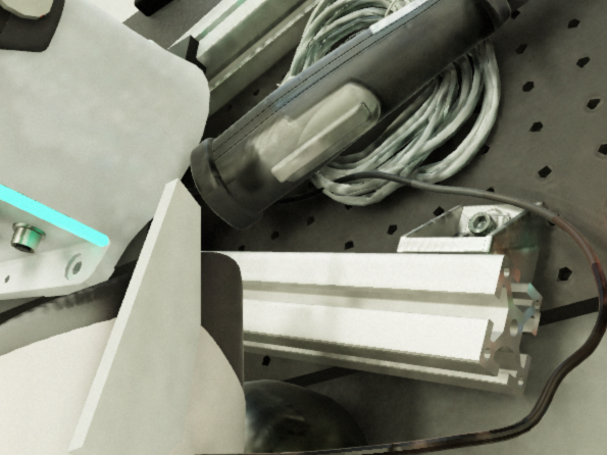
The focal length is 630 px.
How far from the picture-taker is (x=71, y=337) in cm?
18.9

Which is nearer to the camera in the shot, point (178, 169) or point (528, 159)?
point (528, 159)

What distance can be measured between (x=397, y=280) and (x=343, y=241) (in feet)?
0.28

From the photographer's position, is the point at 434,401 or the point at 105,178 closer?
the point at 434,401

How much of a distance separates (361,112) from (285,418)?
142 mm

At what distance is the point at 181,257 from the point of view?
0.21 m

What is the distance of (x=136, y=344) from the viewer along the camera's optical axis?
0.19 m

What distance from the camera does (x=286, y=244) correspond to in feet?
1.15

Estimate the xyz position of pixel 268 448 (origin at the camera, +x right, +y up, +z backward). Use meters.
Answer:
(-0.013, -0.085, -0.238)

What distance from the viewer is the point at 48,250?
0.39 metres

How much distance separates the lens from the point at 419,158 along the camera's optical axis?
30.0 centimetres

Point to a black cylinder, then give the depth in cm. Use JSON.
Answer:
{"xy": [285, 122], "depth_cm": 31.1}

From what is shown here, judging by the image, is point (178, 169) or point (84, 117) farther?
point (178, 169)

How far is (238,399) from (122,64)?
199mm

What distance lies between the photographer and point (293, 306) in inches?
10.50

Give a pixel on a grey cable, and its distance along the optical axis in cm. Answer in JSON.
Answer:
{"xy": [436, 110], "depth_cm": 30.7}

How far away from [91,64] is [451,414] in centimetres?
24.2

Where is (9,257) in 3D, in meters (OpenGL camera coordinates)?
(-0.186, -0.020, -0.419)

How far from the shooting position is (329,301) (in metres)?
0.27
